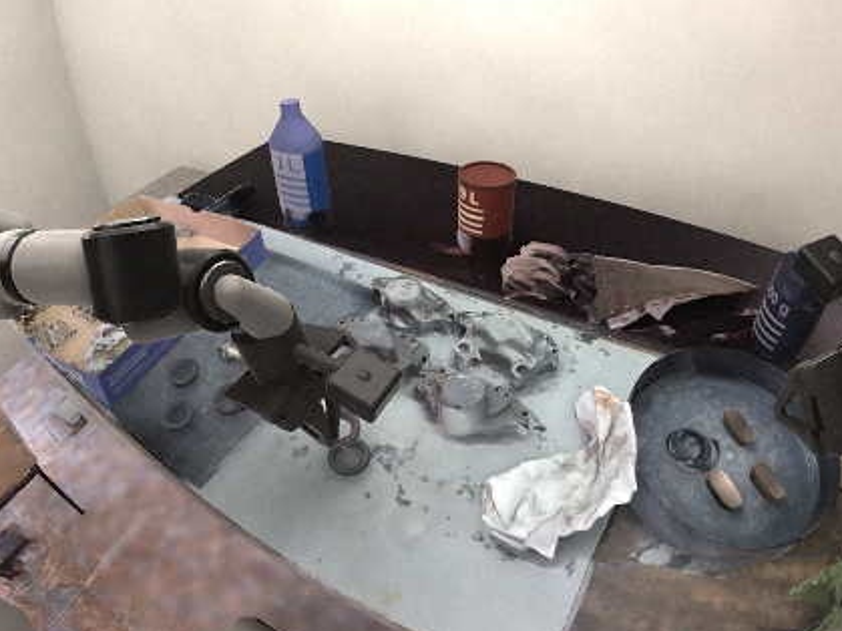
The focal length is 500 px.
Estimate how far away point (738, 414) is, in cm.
47.0
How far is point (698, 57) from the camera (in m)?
0.680
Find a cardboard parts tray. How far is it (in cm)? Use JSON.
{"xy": [115, 382], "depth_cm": 51.3}
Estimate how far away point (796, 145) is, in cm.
66.5
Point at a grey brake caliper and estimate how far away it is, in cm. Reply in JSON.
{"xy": [479, 404], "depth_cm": 47.4}
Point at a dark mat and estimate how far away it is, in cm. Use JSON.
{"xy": [177, 449], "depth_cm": 47.5}
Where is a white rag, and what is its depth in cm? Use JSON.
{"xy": [581, 477], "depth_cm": 43.9}
